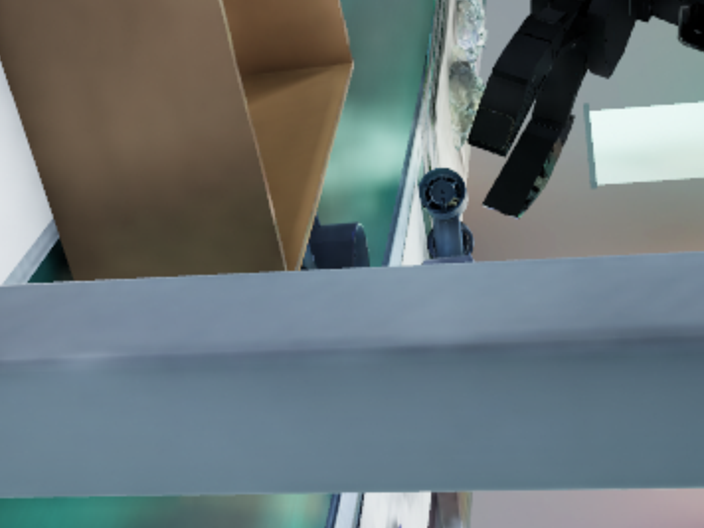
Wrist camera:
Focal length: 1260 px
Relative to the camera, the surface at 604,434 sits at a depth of 11.8 inches.
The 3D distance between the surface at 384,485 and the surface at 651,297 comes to 3.2 inches.
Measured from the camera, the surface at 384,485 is 12.5 inches away.
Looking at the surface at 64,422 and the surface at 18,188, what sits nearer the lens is the surface at 64,422.
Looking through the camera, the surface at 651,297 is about 12.0 inches away.
